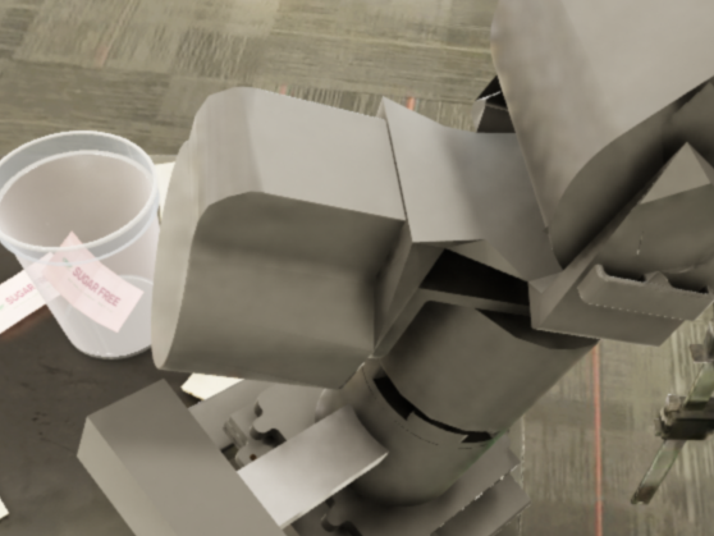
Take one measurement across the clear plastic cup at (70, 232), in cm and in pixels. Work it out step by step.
Real size ≈ 12.3 cm
Edge pixels: (70, 131), (70, 341)
Size in the image = 341 - 131 = 210 px
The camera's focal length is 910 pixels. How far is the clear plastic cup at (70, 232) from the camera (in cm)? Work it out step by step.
Distance from the camera = focal length * real size / size in the image = 910 * 12.3 / 210 = 53.3 cm
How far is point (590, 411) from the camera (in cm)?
176.5
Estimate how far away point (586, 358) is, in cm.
183.8
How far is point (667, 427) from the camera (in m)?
0.67
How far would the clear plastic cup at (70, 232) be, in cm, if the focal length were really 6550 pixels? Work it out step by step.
Distance from the camera = focal length * real size / size in the image = 6550 * 12.3 / 210 = 383.6 cm
